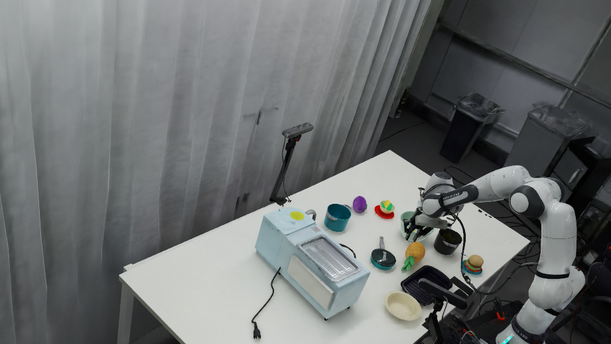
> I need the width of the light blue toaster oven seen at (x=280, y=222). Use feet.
0.8 feet
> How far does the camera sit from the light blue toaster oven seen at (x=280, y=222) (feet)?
7.7 feet
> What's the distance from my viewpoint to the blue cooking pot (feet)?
9.1 feet
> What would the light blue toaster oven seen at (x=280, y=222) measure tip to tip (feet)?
1.6 feet
